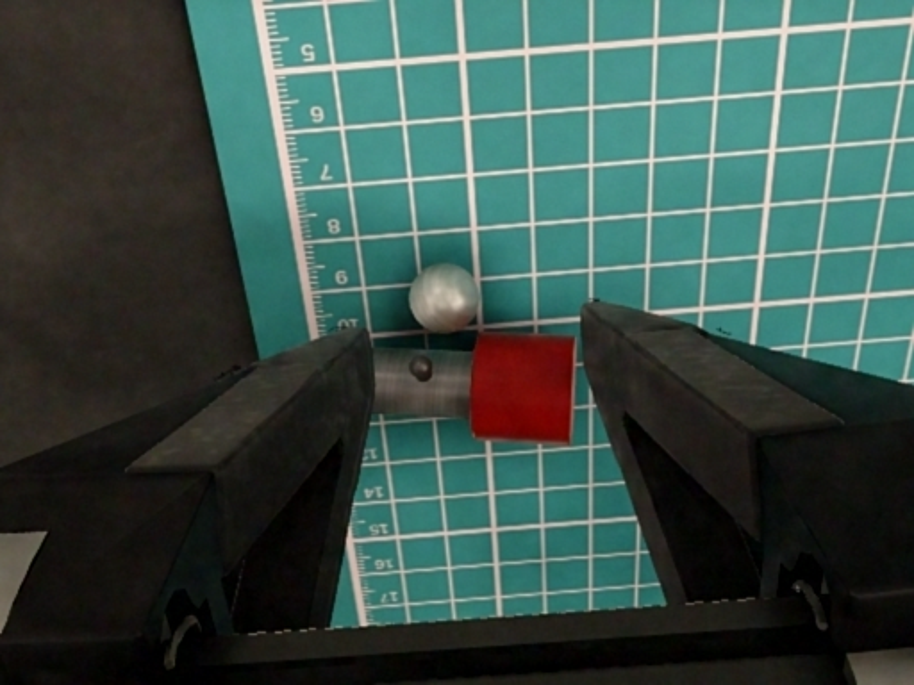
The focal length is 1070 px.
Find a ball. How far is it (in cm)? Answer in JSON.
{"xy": [445, 295], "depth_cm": 17.7}
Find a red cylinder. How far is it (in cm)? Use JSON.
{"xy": [538, 402], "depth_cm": 17.9}
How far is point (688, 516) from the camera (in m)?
0.14
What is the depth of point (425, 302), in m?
0.18
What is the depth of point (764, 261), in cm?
18.9
